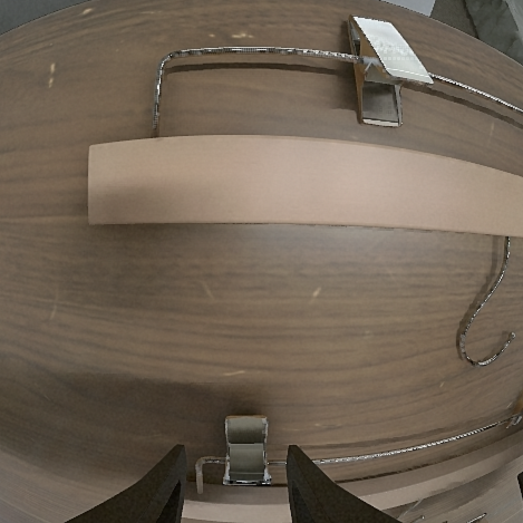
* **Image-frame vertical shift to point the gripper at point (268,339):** up
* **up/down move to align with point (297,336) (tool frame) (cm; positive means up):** 4.6
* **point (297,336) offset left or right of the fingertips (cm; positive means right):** 2.4
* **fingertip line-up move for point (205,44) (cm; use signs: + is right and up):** [-1.2, 16.2]
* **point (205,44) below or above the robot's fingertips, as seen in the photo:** above
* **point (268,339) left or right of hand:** right
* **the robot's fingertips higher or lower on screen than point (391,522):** higher
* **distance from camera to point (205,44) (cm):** 9.0
